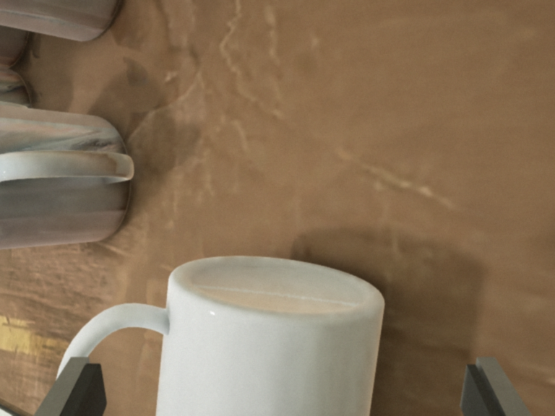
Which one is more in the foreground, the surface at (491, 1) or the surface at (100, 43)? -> surface at (491, 1)
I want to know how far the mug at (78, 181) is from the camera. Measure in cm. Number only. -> 31.4
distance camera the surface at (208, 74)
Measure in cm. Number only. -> 29.6
